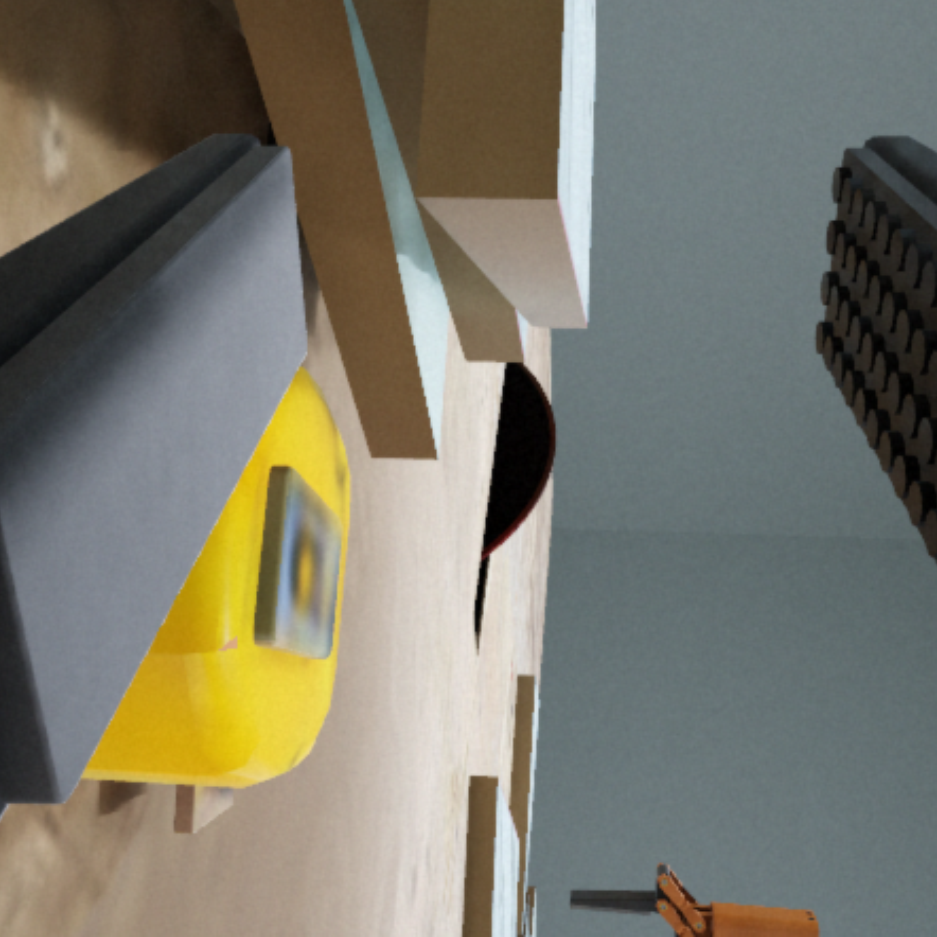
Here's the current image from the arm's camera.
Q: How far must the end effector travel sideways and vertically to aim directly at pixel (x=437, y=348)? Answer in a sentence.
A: Relative to where the gripper currently aims, pixel (x=437, y=348) lies 28 mm to the left and 67 mm down.
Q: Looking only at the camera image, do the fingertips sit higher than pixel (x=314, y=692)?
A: Yes.
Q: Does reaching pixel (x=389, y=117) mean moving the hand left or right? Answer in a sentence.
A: To line up with pixel (x=389, y=117), the gripper must shift left.
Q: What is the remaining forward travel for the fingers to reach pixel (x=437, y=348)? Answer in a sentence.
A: Only counting the approach direction, pixel (x=437, y=348) is forward of the fingertip plane by 146 mm.
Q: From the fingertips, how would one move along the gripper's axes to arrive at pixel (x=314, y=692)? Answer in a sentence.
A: Measured from the fingertips in the gripper frame, pixel (x=314, y=692) lies 36 mm to the left, 80 mm down and 34 mm forward.
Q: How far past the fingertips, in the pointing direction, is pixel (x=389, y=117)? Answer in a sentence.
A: Along the tool axis, pixel (x=389, y=117) sits beyond the tool tip by 100 mm.
